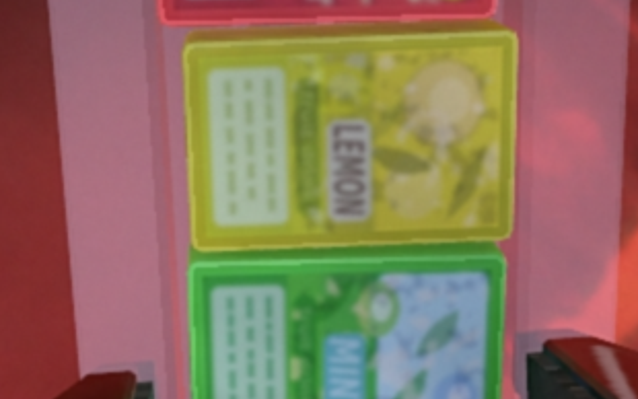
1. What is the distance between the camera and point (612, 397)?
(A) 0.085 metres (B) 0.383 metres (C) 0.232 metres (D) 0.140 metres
A
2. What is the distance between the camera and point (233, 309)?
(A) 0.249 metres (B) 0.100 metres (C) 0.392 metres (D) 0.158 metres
B
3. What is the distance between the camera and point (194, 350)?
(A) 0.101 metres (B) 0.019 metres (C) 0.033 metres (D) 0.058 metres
A
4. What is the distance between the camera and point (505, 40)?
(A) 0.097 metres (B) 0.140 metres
A
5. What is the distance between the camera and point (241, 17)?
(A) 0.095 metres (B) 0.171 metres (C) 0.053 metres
A
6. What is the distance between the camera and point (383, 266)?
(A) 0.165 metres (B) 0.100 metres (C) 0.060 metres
B
